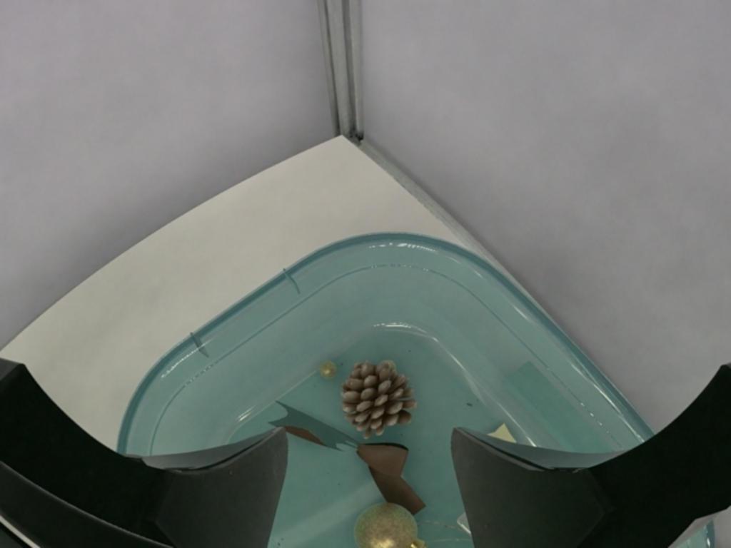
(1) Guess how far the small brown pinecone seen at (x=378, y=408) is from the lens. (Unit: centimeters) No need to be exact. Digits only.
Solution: 19
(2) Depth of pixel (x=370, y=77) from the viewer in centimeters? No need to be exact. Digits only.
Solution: 33
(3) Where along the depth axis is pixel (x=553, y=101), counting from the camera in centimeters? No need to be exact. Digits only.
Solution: 17
